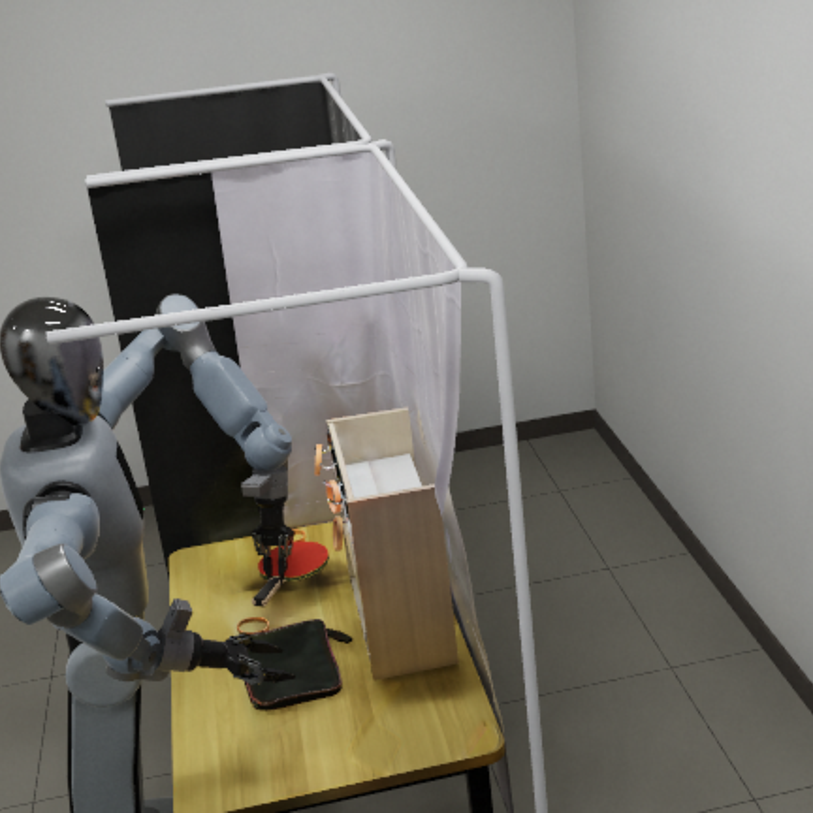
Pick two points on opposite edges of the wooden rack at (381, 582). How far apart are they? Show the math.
Actual size: about 56.9 cm
Opposite edges: (362, 414), (423, 669)
Apparent size = sqrt((423 - 362)^2 + (669 - 414)^2) = 262 px
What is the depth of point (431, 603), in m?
2.57
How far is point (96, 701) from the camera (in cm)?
251.8
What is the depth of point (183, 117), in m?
3.82
